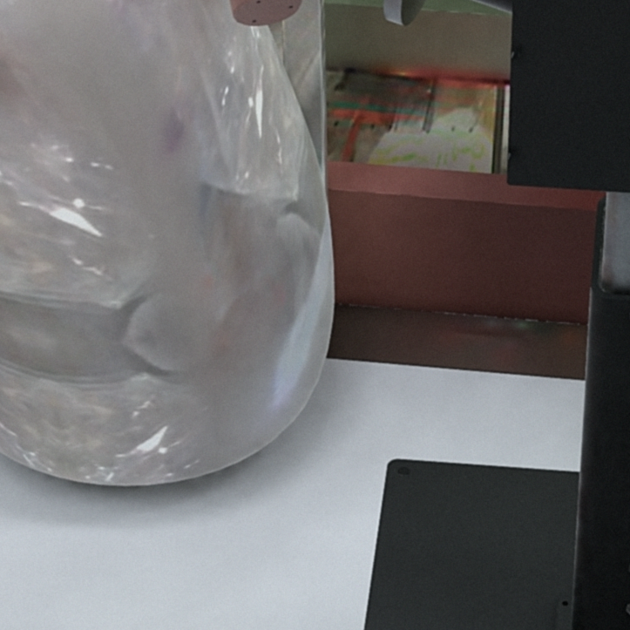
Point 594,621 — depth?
3.02 m.
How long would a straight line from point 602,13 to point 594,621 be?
0.75 m.
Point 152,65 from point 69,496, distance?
0.66 m.
